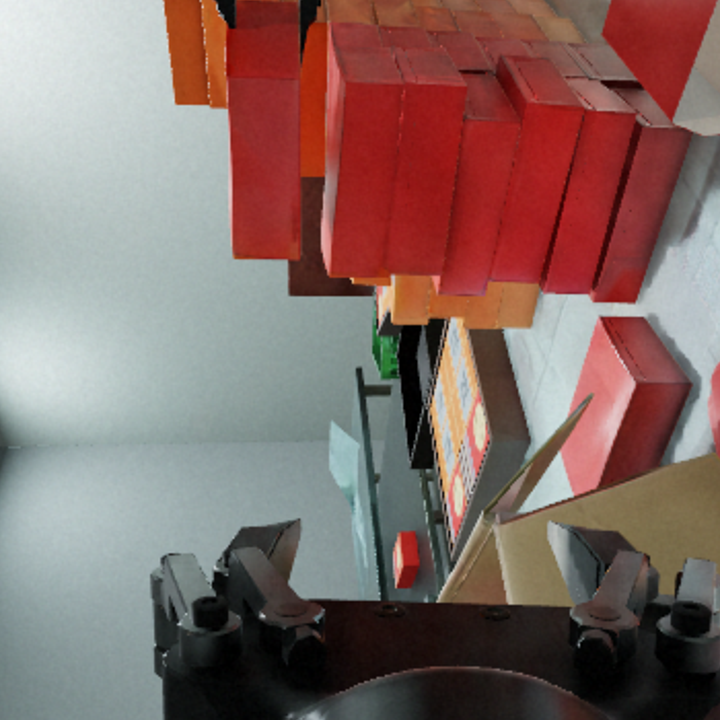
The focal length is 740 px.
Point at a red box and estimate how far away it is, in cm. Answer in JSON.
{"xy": [254, 231], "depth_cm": 56.2}
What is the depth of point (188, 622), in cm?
11.8
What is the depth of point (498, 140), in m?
0.553
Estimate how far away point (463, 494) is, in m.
1.121
